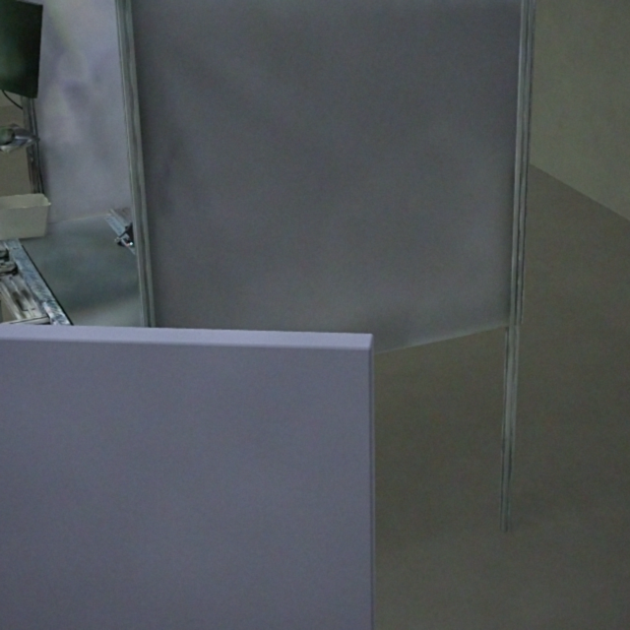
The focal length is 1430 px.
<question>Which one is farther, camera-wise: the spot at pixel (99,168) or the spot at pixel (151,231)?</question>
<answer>The spot at pixel (99,168).</answer>
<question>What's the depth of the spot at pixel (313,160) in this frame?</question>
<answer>3.6 m.</answer>
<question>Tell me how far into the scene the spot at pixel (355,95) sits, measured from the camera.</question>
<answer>3.6 m.</answer>
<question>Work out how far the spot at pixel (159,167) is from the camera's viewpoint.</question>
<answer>3.4 m.</answer>
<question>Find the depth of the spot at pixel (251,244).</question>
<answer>3.6 m.</answer>
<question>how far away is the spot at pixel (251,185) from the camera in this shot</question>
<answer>3.5 m.</answer>
